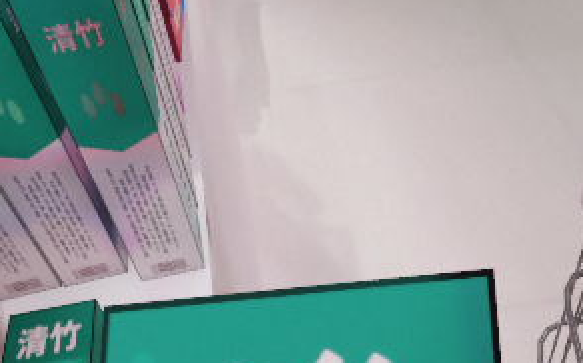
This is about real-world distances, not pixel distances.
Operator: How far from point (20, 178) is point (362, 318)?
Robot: About 12.8 inches, straight-line.
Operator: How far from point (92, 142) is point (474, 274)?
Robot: About 11.5 inches, straight-line.
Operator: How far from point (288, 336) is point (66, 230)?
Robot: About 13.7 inches, straight-line.
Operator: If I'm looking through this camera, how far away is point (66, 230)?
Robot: Its depth is about 15.4 inches.
